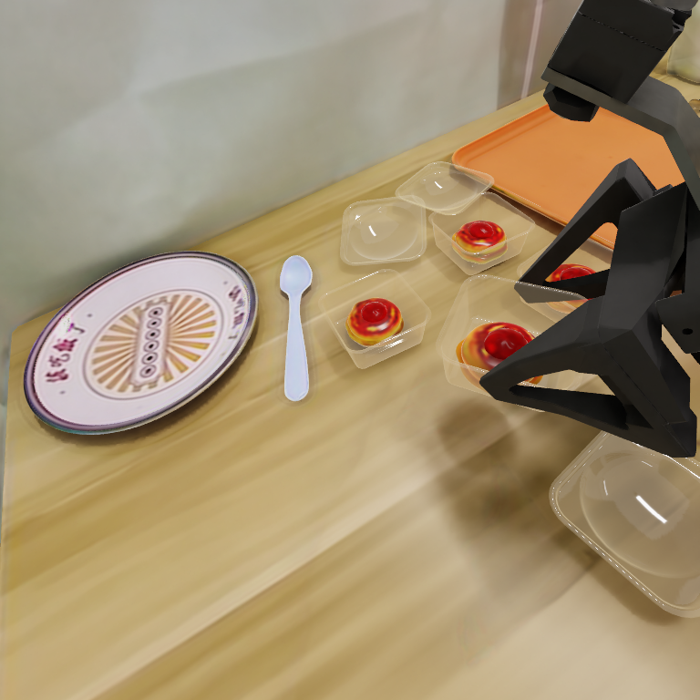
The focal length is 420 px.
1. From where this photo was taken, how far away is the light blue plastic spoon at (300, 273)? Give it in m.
Roughly 0.386 meters.
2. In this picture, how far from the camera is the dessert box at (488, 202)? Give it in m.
Roughly 0.382 meters.
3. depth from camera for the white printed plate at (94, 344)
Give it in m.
Roughly 0.367 meters.
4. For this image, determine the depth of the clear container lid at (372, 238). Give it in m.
Roughly 0.403 meters.
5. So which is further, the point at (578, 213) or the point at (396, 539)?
The point at (396, 539).
